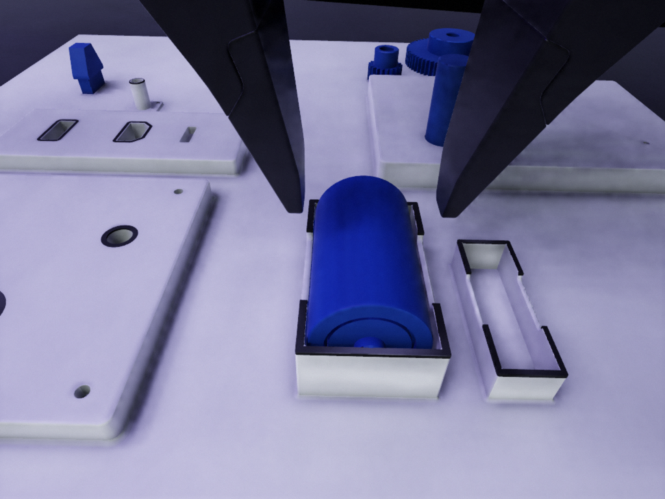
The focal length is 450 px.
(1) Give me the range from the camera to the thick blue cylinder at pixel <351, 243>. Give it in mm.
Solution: About 123mm.
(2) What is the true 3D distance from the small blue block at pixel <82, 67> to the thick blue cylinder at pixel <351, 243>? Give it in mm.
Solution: About 234mm.
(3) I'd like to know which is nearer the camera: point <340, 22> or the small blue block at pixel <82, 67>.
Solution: The small blue block at pixel <82, 67>.
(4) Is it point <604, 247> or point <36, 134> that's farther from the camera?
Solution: Point <36, 134>.
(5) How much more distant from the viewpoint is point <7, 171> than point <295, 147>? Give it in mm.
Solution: About 104mm.
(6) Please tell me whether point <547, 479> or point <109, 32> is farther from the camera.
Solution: Point <109, 32>.
